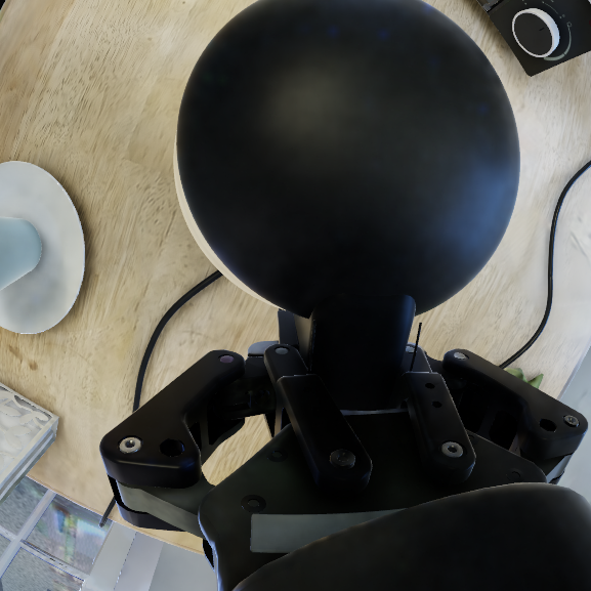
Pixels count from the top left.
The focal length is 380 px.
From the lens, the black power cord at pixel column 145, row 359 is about 0.33 m away.
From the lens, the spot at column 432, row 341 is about 0.35 m away.
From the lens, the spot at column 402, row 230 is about 0.09 m away.
